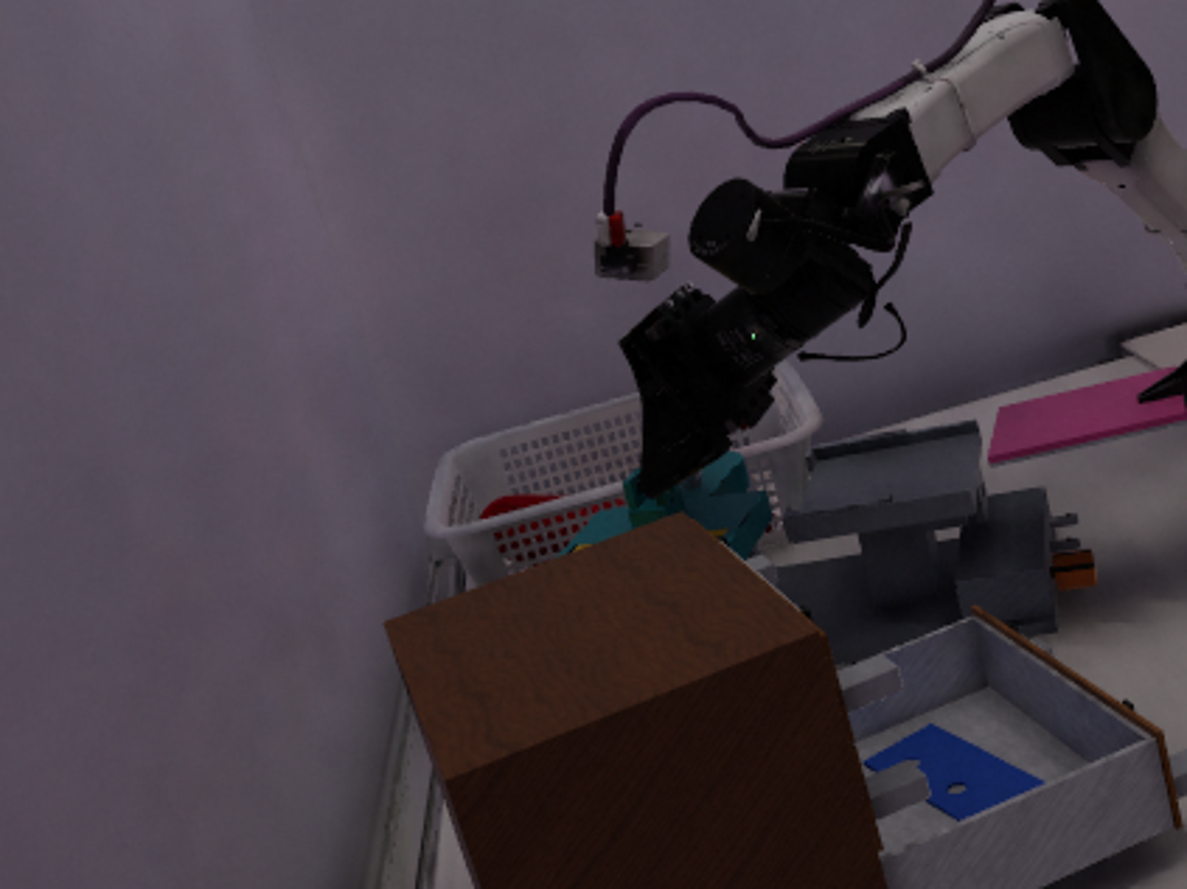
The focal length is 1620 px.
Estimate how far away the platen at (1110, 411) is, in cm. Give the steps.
Physical size ≈ 12.8 cm
Edges: (990, 439), (1179, 395)
Apparent size = √((1179 − 990)² + (439 − 395)²) = 194 px
Depth = focal length × physical size ÷ apparent size = 1620 × 12.8 ÷ 194 = 106.9 cm
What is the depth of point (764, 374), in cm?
110.1
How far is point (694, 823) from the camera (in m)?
0.75
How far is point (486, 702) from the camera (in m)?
0.77
